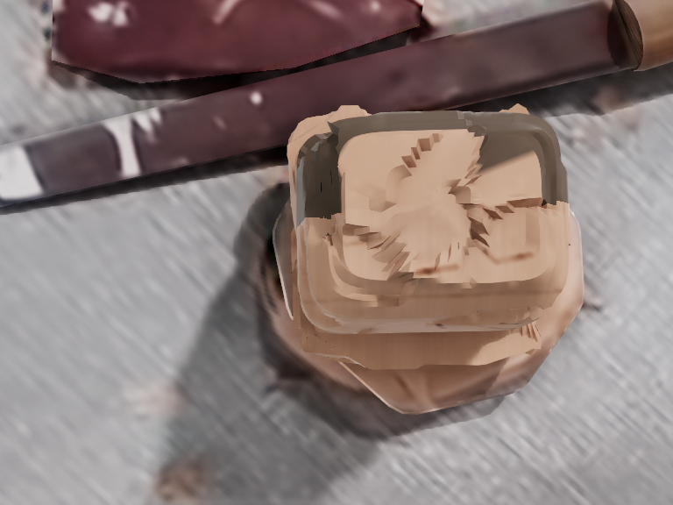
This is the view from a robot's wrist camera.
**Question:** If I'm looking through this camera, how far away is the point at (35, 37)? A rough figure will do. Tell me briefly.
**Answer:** 26 centimeters from the camera.

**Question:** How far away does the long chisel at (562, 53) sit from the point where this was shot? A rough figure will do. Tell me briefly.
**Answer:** Around 25 centimeters.

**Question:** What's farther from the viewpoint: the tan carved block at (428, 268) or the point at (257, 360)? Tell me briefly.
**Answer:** The point at (257, 360), it's more distant.

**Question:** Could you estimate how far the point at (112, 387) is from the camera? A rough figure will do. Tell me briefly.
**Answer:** It's 25 centimeters away.

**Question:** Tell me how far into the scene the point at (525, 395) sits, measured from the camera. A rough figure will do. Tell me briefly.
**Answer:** 25 centimeters from the camera.

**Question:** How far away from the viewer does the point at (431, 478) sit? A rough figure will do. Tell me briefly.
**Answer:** The depth is 25 centimeters.

